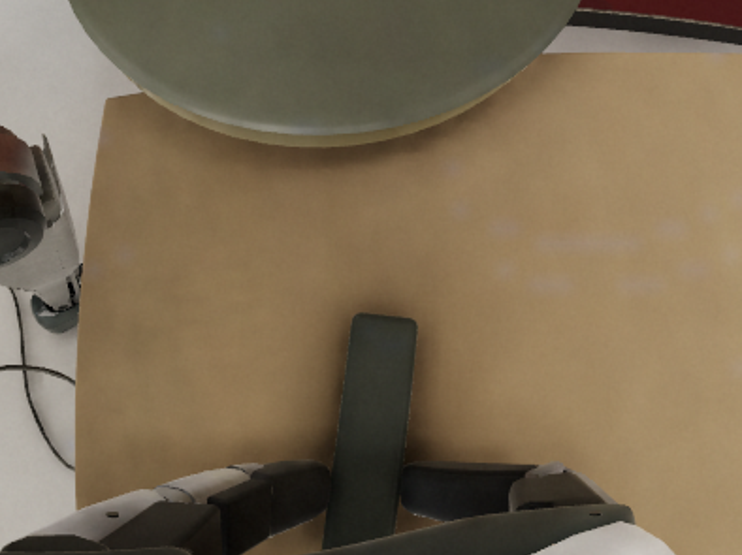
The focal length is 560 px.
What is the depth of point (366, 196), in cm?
19.1
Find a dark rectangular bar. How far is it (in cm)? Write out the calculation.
Location: (381, 443)
Opposite edges: (337, 430), (406, 439)
Apparent size = √((406 - 337)² + (439 - 430)²) = 70 px
Real size ≈ 2.0 cm
Distance from the camera = focal length × real size / apparent size = 560 × 2.0 / 70 = 16.0 cm
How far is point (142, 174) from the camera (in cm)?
20.3
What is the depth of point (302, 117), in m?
0.159
